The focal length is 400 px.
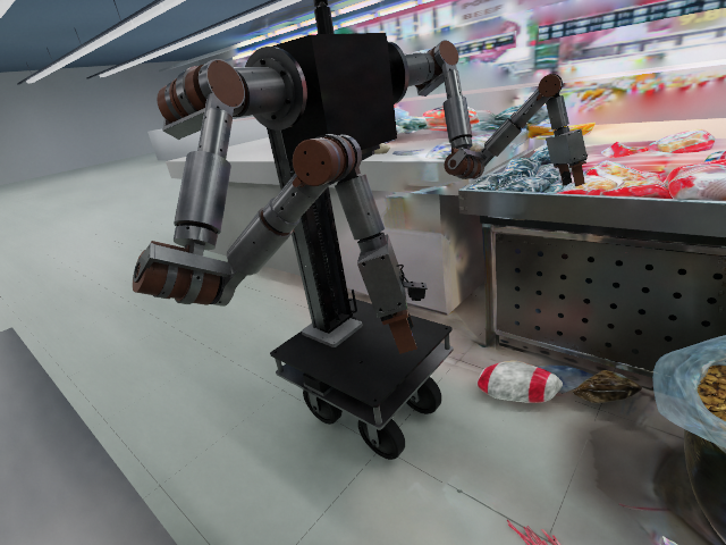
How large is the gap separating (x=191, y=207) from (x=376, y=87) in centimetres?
67.3

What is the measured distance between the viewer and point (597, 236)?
1.431 m

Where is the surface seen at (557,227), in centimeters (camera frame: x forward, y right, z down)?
(150.2, 73.6, -16.9)

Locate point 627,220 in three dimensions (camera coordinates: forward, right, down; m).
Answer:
(1.271, 0.847, -0.165)

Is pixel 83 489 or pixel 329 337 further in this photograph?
pixel 329 337

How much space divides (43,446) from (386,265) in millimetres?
591

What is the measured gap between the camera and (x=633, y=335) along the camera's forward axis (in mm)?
1495

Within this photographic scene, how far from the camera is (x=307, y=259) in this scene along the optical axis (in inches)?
54.03

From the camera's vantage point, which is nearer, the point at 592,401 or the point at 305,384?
the point at 305,384

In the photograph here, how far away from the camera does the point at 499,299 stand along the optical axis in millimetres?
1808

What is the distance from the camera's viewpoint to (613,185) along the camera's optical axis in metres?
1.323

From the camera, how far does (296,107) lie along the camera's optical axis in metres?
0.905

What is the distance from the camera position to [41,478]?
54.9cm

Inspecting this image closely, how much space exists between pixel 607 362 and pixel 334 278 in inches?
45.42

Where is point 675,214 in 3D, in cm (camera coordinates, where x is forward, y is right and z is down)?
(118.4, 93.1, -17.4)

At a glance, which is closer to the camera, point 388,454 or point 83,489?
point 83,489

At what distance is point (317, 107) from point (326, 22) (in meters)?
0.234

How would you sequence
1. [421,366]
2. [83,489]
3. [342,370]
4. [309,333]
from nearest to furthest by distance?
[83,489]
[342,370]
[421,366]
[309,333]

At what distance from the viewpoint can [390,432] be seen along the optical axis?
1349mm

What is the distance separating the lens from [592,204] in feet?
4.323

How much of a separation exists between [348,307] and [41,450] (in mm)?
1056

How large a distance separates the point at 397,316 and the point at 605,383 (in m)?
1.390

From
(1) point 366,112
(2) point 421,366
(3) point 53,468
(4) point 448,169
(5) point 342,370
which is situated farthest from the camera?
(2) point 421,366
